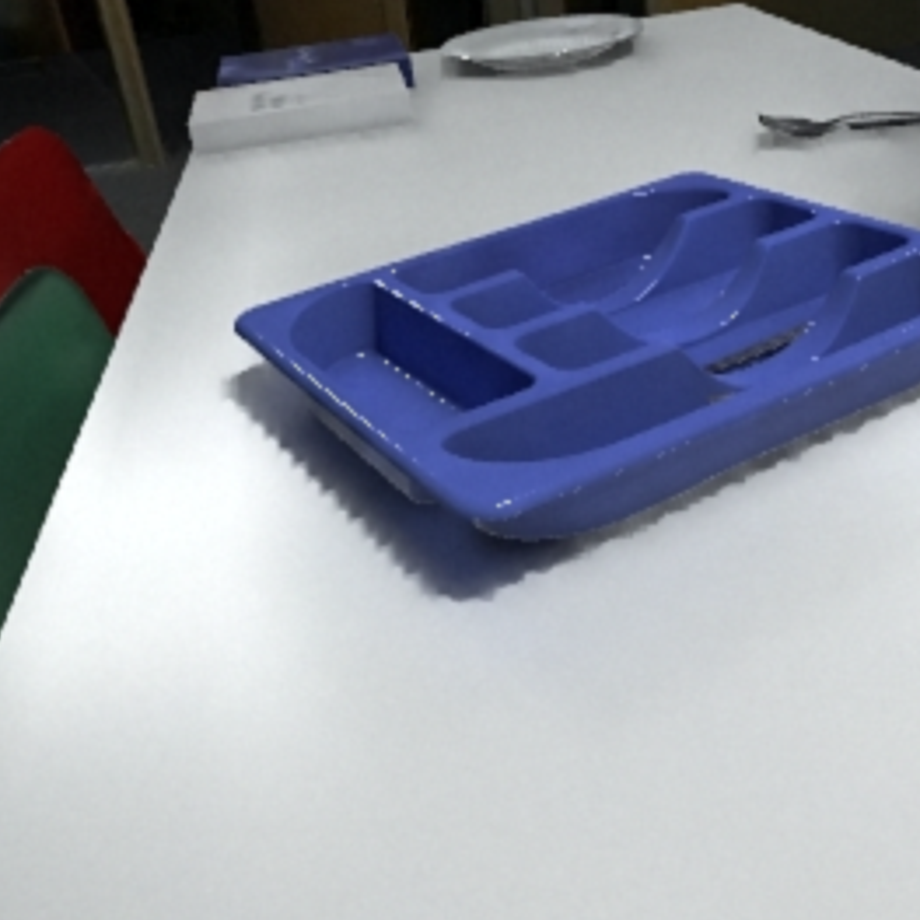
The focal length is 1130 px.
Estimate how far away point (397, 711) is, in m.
0.401
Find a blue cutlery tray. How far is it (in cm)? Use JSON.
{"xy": [456, 341], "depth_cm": 58.5}
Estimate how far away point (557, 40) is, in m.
1.494
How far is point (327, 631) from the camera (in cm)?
44.7
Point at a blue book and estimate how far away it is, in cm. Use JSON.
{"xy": [236, 75], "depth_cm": 139.4}
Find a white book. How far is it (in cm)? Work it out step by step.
Location: (264, 106)
Edge pixels: (189, 125), (408, 91)
Size in pixels = √((408 - 189)² + (125 - 91)²) = 222 px
True size ≈ 23.2 cm
Distance from the camera = focal length × true size / size in pixels = 1130 × 23.2 / 222 = 118.1 cm
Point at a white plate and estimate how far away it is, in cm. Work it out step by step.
Location: (599, 29)
Edge pixels: (440, 55), (643, 30)
Size in pixels = √((643 - 440)² + (55 - 30)²) = 205 px
True size ≈ 25.3 cm
Distance from the camera = focal length × true size / size in pixels = 1130 × 25.3 / 205 = 139.5 cm
